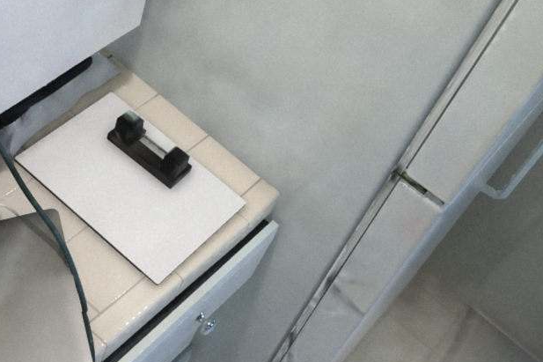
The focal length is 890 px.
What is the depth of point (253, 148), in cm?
140.6
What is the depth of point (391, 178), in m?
1.265
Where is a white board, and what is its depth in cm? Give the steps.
Position in the image: (84, 174)
Opposite edges: (64, 123), (201, 244)
Span in pixels = √((201 − 64)² + (244 − 123)²) = 183 px
Physical span ≈ 29.0 cm
Distance from the camera = focal length × physical span ÷ span in pixels = 890 × 29.0 ÷ 183 = 141.0 cm
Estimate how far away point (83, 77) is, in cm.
145.6
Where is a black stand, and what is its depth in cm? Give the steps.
Position in the image: (126, 130)
Opposite edges: (116, 122), (184, 176)
Span in pixels = √((184 − 116)² + (176 − 122)²) = 87 px
Physical span ≈ 13.4 cm
Distance from the camera = focal length × physical span ÷ span in pixels = 890 × 13.4 ÷ 87 = 137.1 cm
